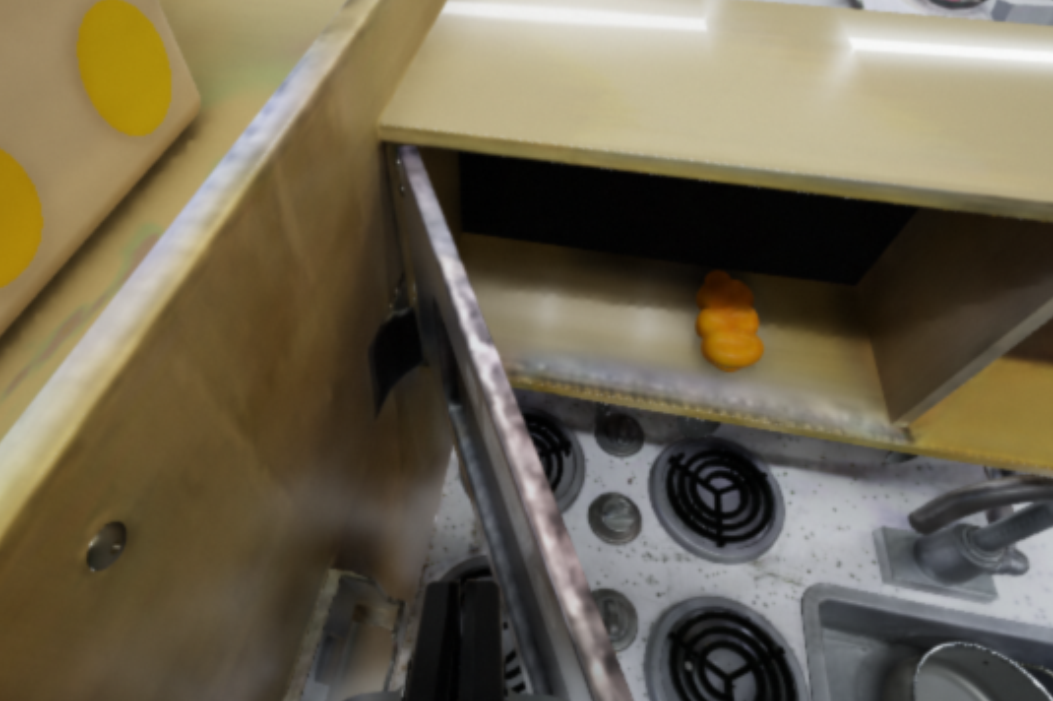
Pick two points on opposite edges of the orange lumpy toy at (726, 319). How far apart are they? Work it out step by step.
Actual size: about 4.1 cm
Endpoints: (694, 327), (757, 313)
Size in the image = sqrt((757 - 694)^2 + (327 - 313)^2) = 65 px
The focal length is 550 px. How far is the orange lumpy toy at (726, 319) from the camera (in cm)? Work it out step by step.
Distance = focal length * actual size / size in the image = 550 * 4.1 / 65 = 34.7 cm
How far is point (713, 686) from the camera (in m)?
0.467
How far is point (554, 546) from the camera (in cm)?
14.1
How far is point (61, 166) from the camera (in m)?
0.139
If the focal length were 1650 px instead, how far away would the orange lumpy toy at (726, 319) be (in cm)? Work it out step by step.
Distance = focal length * actual size / size in the image = 1650 * 4.1 / 65 = 104.1 cm
